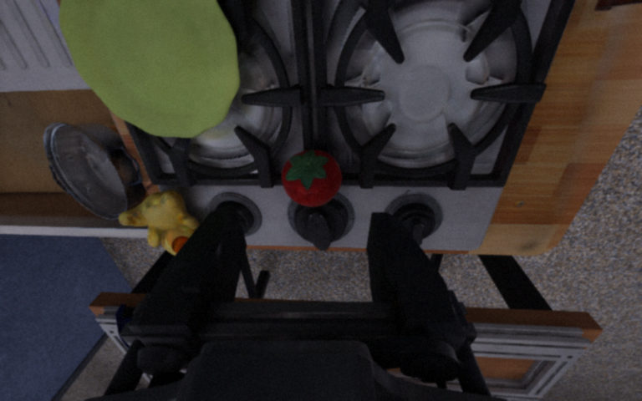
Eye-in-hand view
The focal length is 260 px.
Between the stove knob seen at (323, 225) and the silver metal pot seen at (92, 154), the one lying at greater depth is the silver metal pot.
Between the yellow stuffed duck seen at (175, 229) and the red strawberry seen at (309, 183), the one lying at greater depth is the yellow stuffed duck.
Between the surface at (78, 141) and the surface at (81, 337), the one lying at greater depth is the surface at (81, 337).
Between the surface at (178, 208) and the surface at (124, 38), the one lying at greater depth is the surface at (178, 208).
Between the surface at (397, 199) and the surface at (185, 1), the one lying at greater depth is the surface at (397, 199).
